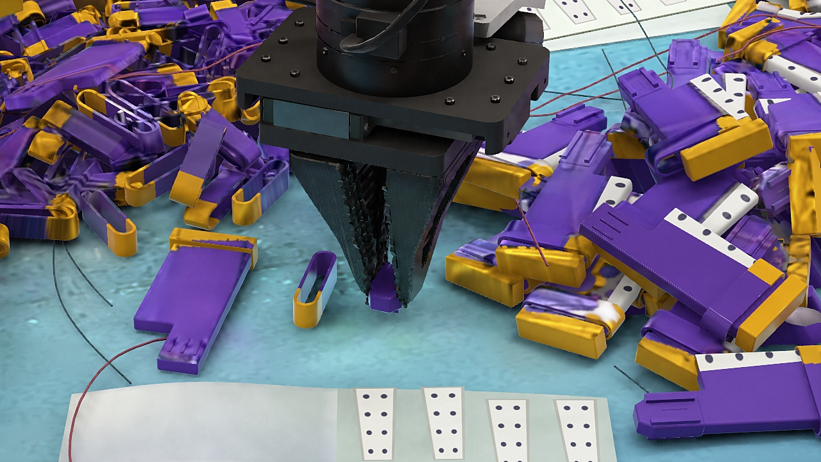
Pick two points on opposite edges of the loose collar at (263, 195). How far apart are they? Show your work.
True size ~ 1.5 cm
Endpoints: (248, 180), (272, 204)
Apparent size = sqrt((272 - 248)**2 + (204 - 180)**2) = 34 px
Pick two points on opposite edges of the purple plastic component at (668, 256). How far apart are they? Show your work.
True size ~ 8.5 cm
Endpoints: (592, 212), (783, 322)
Apparent size = sqrt((783 - 592)**2 + (322 - 212)**2) = 220 px
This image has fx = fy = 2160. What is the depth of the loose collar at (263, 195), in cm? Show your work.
Distance from the camera = focal length * true size / apparent size = 2160 * 1.5 / 34 = 95.3 cm
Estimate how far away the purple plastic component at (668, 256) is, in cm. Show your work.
Distance from the camera = focal length * true size / apparent size = 2160 * 8.5 / 220 = 83.5 cm
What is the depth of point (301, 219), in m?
0.907
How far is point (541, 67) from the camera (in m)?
0.788
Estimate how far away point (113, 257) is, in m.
0.879
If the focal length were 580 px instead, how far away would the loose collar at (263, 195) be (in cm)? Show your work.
Distance from the camera = focal length * true size / apparent size = 580 * 1.5 / 34 = 25.6 cm
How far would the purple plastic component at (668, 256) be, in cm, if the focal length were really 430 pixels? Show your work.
Distance from the camera = focal length * true size / apparent size = 430 * 8.5 / 220 = 16.6 cm
